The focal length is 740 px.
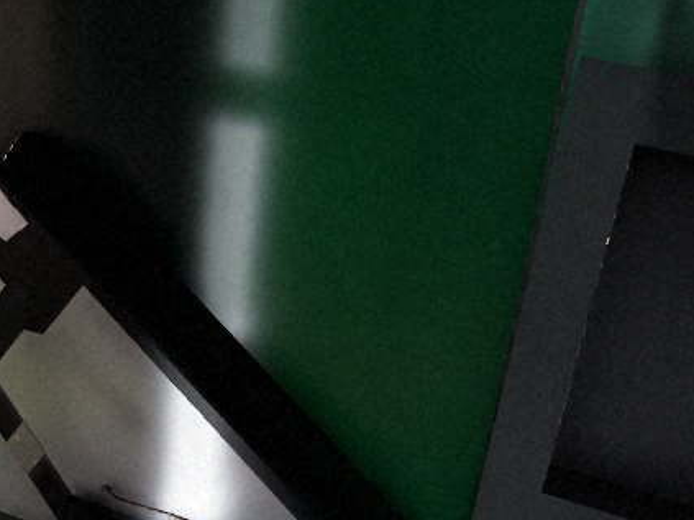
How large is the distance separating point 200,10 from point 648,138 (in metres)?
0.175

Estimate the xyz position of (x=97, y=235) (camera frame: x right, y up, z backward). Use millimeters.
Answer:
(-98, 9, -312)

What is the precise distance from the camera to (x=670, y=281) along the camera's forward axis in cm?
20.8

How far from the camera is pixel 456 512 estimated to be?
0.920 feet

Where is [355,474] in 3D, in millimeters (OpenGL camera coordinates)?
(3, -85, -288)

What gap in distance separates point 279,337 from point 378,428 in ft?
0.175

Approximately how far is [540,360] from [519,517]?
0.051m

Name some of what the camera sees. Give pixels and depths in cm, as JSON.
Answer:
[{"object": "rectangular panel", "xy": [18, 415], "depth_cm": 31.3}]

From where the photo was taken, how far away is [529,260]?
0.760 feet

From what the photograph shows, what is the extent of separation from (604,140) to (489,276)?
0.266 feet

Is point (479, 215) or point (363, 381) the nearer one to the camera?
point (479, 215)

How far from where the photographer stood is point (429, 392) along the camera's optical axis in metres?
0.277

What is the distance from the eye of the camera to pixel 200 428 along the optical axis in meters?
0.280

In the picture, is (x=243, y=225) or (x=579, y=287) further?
(x=243, y=225)

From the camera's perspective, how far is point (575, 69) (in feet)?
0.716

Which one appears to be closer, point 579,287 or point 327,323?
point 579,287

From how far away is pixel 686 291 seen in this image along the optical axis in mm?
207

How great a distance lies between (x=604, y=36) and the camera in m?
0.214
